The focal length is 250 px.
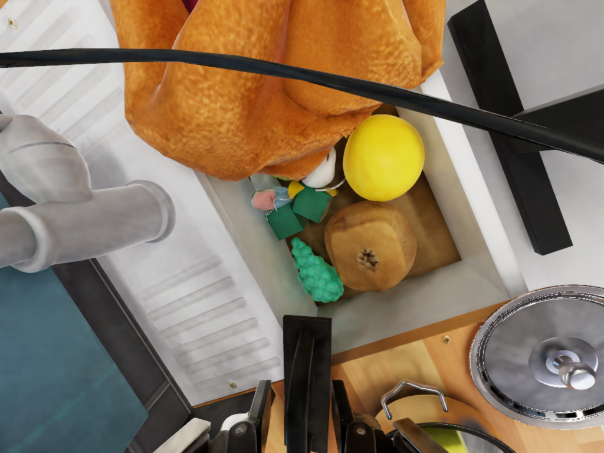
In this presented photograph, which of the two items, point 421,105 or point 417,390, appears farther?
point 417,390

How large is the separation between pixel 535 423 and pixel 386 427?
0.096m

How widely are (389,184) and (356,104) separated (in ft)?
0.193

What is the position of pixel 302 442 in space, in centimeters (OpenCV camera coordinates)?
(0.0, 11.6, 13.5)

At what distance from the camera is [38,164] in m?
0.121

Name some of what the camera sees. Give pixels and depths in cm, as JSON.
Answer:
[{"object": "grey rounded cylinder", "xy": [22, 161], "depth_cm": 11.9}, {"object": "green toy", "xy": [315, 272], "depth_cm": 24.8}, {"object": "brown rounded block", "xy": [361, 249], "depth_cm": 19.9}, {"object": "black rectangular slab", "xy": [306, 340], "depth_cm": 16.5}, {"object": "yellow ball", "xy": [385, 173], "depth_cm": 17.5}, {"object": "grey cylindrical fixture", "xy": [80, 230], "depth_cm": 12.4}]

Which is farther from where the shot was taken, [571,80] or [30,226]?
[571,80]

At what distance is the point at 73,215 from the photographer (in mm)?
123

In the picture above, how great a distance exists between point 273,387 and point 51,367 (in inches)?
5.52

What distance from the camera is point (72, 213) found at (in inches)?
4.86

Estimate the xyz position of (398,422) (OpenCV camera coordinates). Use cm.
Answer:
(4.1, 8.3, 10.7)

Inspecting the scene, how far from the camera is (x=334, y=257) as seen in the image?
0.703 ft

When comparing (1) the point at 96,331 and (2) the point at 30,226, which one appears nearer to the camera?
(2) the point at 30,226

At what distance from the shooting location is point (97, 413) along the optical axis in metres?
0.136

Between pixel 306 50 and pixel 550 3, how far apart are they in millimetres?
766

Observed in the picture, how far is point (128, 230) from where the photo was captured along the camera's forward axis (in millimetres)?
148

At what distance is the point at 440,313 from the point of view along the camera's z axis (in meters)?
0.183

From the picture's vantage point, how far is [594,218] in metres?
0.624
